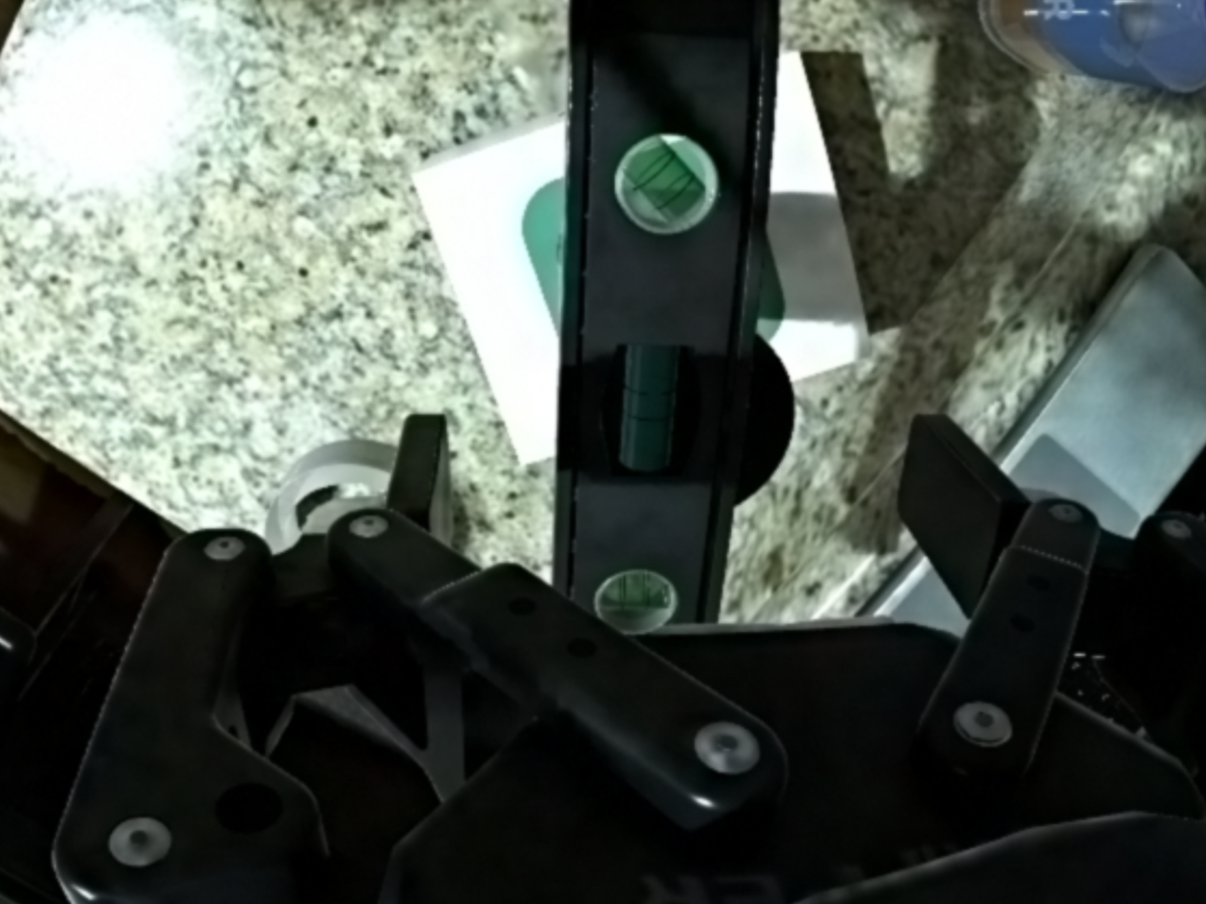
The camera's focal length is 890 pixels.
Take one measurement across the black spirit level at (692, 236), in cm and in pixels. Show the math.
True size ~ 3.9 cm
Edges: (561, 233), (765, 239)
Size in the image = sqrt((765 - 561)**2 + (239 - 233)**2) = 204 px
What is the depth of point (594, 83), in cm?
15.5
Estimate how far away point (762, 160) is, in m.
0.16
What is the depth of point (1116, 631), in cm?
10.9
